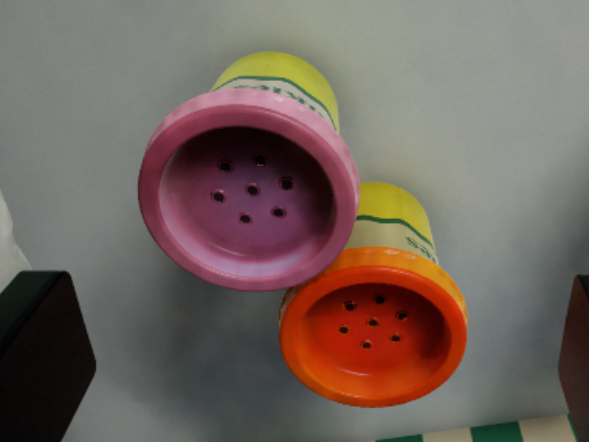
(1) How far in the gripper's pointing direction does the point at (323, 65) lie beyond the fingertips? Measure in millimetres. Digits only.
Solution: 94
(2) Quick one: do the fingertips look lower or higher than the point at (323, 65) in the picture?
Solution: lower
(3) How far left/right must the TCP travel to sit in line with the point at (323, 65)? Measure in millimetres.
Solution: left 7
